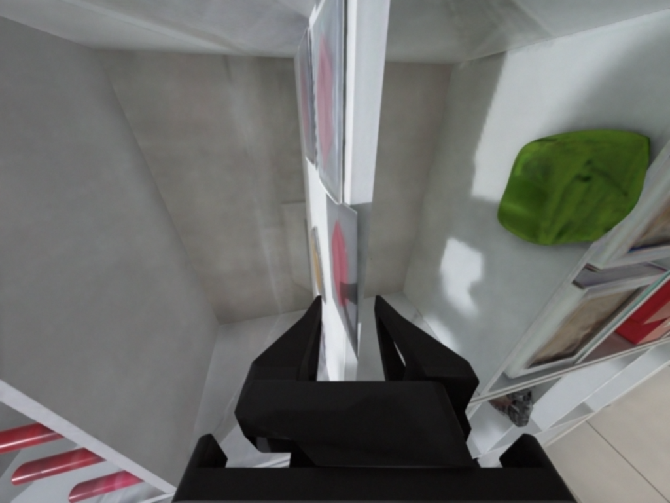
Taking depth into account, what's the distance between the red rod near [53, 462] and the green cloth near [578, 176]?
55.9cm
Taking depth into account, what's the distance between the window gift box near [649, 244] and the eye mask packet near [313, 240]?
42.5cm
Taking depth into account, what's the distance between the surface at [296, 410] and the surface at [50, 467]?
33.3cm
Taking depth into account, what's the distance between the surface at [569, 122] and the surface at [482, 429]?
87.6cm
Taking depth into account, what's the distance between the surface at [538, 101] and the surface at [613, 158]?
11.6cm
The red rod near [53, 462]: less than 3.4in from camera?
No
